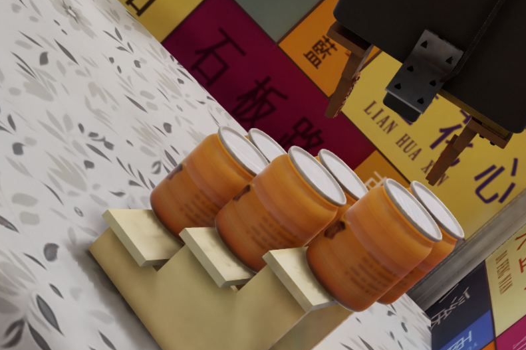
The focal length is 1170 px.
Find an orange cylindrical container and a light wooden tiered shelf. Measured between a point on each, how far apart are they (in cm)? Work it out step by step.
Orange cylindrical container: at (348, 247), depth ≈ 86.0 cm
Light wooden tiered shelf: at (219, 337), depth ≈ 87.6 cm
Difference in the image plane ≈ 11.8 cm
Depth difference = 87.6 - 86.0 = 1.6 cm
Total distance = sqrt(difference in the image plane^2 + depth difference^2) = sqrt(11.8^2 + 1.6^2) = 11.9 cm
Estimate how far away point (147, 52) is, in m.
1.440
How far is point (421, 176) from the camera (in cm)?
161.3
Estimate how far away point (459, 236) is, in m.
0.931
